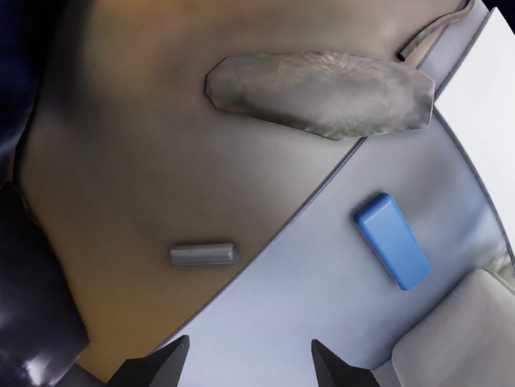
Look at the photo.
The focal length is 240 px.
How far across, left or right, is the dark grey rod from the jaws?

left 0.023 m

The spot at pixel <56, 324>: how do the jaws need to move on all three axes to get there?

left 0.156 m; down 0.041 m; forward 0.028 m

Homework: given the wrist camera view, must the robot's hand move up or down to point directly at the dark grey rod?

up

